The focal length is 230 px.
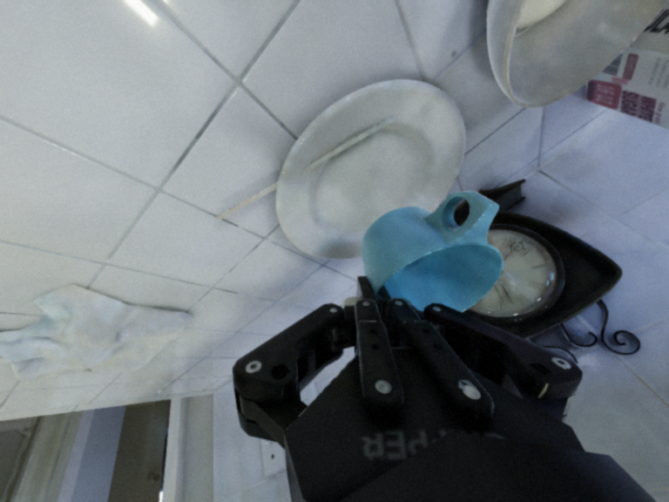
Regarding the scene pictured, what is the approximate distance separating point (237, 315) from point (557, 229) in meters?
0.47

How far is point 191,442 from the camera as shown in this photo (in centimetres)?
63.8

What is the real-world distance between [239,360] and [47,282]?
287 millimetres

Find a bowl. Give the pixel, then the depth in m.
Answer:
(543, 67), 0.191 m

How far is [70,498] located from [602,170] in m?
1.91

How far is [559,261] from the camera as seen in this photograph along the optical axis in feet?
0.88

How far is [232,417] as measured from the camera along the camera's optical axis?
0.56 meters

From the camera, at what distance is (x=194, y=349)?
16.84 inches

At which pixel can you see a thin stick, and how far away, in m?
[326,155], 0.199 m

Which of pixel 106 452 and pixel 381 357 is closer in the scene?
pixel 381 357

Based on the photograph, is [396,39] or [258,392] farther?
[396,39]

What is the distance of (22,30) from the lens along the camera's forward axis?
0.383ft

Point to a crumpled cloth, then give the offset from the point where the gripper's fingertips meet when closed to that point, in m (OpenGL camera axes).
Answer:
[45, 347], offset (-0.371, -0.087, -0.105)

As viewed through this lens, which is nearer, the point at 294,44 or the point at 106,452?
the point at 294,44

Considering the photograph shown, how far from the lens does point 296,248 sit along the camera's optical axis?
1.019 feet

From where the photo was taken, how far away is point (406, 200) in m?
0.29

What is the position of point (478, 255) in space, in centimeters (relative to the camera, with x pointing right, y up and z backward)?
(10.6, -0.4, -17.0)

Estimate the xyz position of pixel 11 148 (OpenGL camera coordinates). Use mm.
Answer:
(-207, 66, -148)

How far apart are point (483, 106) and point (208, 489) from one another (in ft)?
2.95

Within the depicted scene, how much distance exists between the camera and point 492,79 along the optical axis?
22.0 cm
